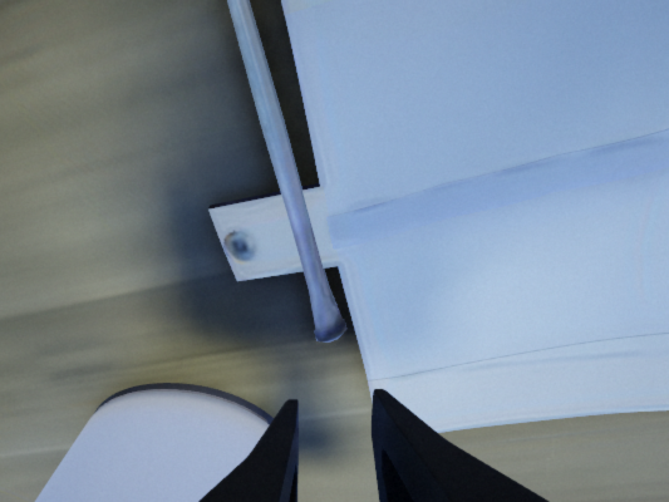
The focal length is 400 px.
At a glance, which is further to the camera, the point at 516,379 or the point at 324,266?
the point at 516,379

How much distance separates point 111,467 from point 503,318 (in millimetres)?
164

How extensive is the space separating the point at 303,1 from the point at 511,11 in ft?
0.182

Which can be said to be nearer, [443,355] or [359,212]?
[359,212]

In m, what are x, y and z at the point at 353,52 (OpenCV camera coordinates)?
(0.005, -0.057, 0.116)

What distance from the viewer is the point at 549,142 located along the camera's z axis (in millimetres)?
128

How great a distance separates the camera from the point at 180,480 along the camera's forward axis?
151 mm

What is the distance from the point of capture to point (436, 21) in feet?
0.369

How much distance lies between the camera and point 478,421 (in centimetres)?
18.5

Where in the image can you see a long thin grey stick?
(308,247)

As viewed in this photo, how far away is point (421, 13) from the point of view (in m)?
0.111

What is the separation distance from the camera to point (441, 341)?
6.58 inches

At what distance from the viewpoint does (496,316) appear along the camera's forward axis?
16.1cm

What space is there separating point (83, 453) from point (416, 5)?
204mm

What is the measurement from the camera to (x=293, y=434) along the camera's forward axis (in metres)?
0.083

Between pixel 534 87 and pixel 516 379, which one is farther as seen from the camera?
pixel 516 379

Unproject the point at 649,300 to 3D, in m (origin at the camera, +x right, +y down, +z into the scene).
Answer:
(0.114, 0.018, 0.155)

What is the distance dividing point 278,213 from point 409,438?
87 millimetres
